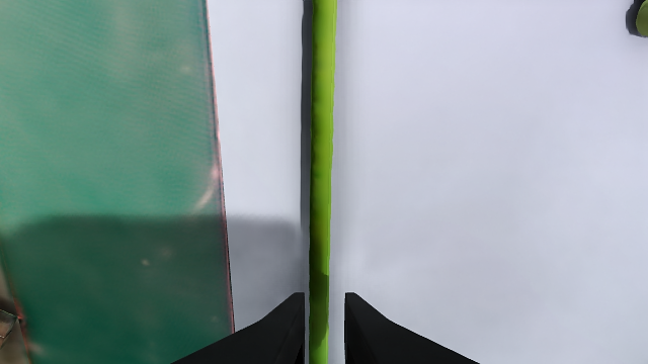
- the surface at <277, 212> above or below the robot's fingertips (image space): above
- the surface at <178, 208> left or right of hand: left
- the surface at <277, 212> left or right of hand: left
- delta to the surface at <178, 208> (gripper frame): left by 4.1 cm, then up by 2.4 cm, then forward by 1.6 cm
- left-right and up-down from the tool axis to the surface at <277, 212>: left by 1.3 cm, then up by 2.3 cm
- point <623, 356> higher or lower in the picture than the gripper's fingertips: lower
